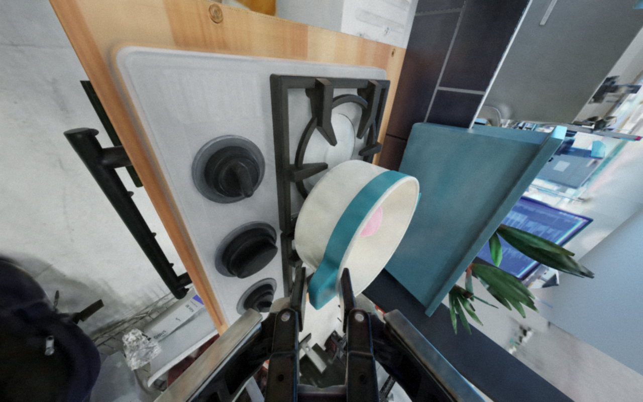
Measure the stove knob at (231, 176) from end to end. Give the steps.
Physical size ≈ 3.5 cm
Opposite edges: (231, 197), (232, 146)
Size in the image = √((232 - 231)² + (197 - 146)²) = 51 px
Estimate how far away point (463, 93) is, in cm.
21.0
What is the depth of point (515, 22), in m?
0.169
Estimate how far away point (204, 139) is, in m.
0.118
